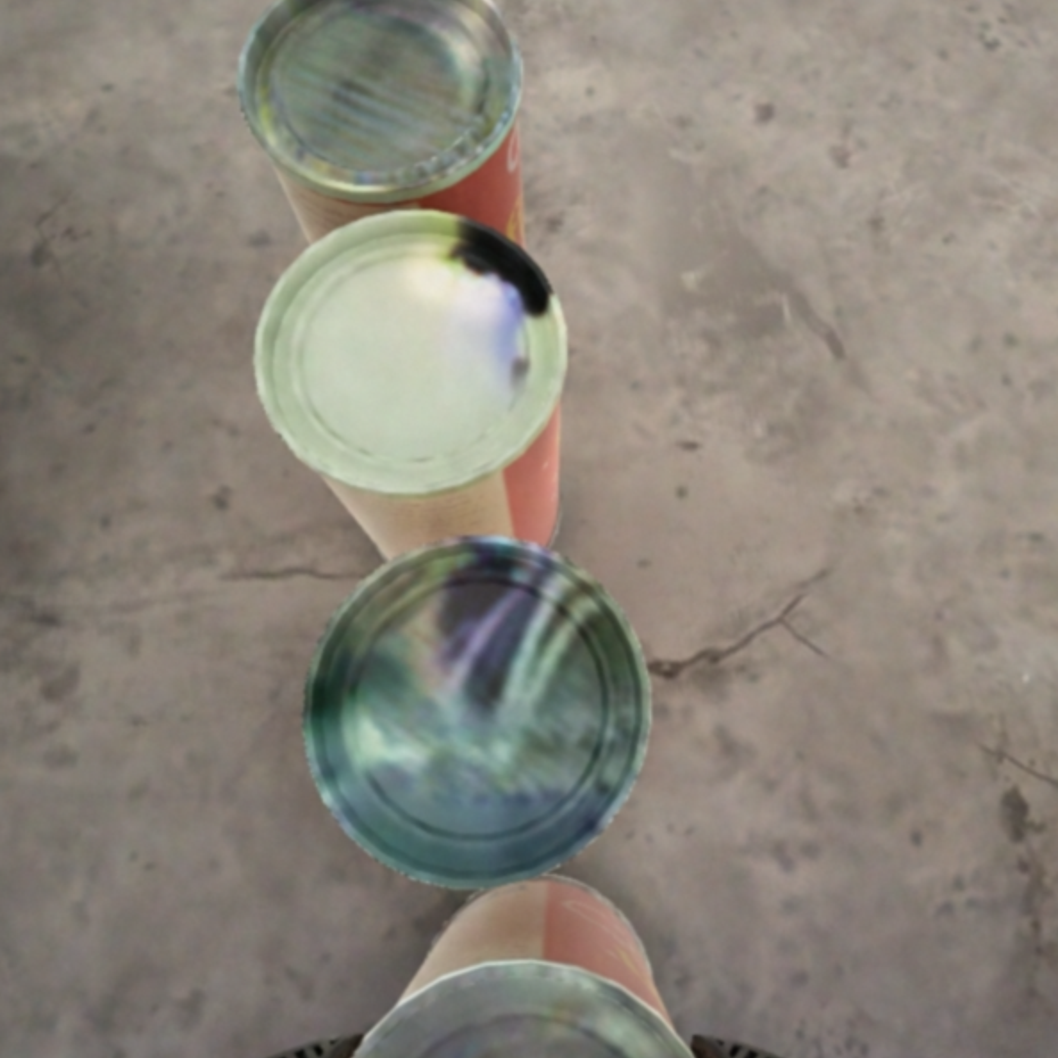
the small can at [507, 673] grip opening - 51 mm
